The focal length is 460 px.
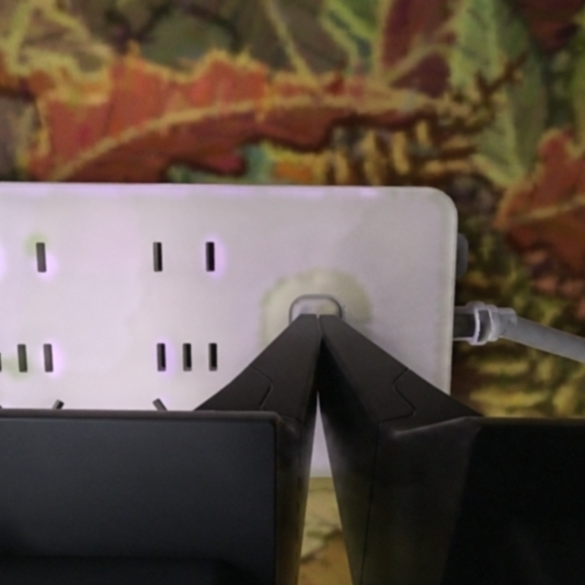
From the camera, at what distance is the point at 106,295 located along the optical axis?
11.6 centimetres

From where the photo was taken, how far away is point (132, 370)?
11.8 centimetres

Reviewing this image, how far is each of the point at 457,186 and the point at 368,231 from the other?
45mm

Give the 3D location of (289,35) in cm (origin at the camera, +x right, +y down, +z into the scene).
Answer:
(-0.1, -7.5, 13.5)

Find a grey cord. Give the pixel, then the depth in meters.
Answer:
(525, 330), 0.129 meters

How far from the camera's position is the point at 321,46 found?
0.445ft

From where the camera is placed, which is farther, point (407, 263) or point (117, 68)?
point (117, 68)

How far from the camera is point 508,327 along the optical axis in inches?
5.04

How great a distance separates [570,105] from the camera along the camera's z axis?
0.454 feet

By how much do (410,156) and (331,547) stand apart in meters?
0.129

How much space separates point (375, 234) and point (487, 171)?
5.1 cm

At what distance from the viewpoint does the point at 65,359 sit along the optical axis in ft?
0.386

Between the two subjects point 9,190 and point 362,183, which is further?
point 362,183

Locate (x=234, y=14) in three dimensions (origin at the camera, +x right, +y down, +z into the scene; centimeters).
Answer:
(-1.7, -8.0, 13.5)

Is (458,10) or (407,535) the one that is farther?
(458,10)

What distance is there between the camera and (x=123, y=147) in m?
0.139

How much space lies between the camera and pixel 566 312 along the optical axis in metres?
0.146
